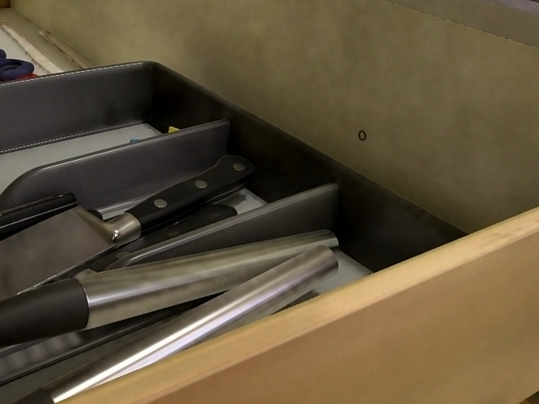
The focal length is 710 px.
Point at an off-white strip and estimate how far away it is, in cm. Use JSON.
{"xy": [47, 67], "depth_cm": 67.2}
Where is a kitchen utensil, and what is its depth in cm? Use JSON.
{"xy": [153, 288], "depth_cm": 30.3}
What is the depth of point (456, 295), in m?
0.24
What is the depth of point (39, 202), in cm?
39.4
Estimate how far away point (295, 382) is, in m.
0.21
